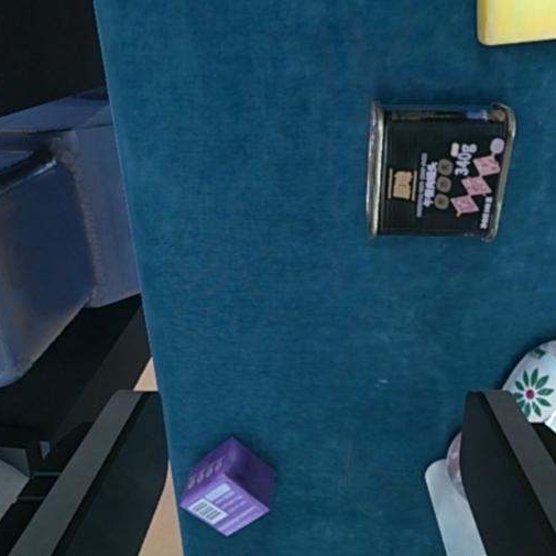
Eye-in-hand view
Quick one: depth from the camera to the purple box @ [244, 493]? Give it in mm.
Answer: Approximately 454 millimetres.
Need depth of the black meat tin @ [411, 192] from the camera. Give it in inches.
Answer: Approximately 12.4 inches.
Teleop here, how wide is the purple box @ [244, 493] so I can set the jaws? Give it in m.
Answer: Approximately 0.089 metres.
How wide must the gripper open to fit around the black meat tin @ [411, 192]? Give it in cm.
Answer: Approximately 9.7 centimetres.
